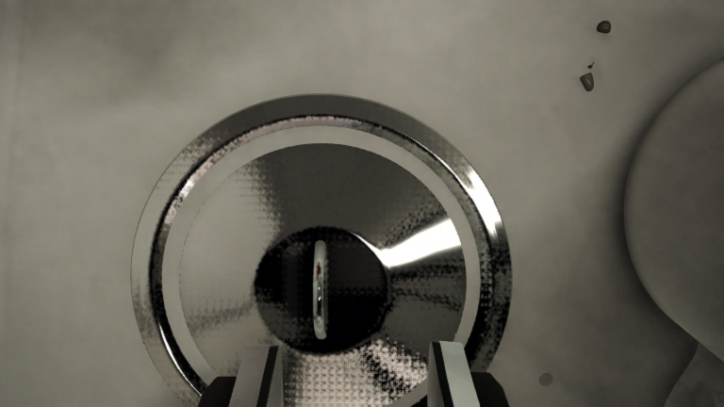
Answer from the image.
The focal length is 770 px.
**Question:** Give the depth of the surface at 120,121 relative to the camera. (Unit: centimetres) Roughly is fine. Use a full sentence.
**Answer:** The surface at 120,121 has a depth from the camera of 19 centimetres.

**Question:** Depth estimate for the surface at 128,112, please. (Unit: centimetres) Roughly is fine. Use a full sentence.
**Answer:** In camera coordinates, the surface at 128,112 has a depth of 19 centimetres.

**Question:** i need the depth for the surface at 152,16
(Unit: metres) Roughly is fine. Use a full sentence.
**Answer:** Along the camera's viewing axis, the surface at 152,16 is 0.19 metres out.

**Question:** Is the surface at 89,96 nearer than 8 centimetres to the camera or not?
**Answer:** no

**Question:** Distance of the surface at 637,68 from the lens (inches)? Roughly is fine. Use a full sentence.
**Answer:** Seen from the camera, the surface at 637,68 lies at a depth of 7 inches.

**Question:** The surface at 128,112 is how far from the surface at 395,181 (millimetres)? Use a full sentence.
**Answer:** The surface at 395,181 and the surface at 128,112 are 68 millimetres apart.

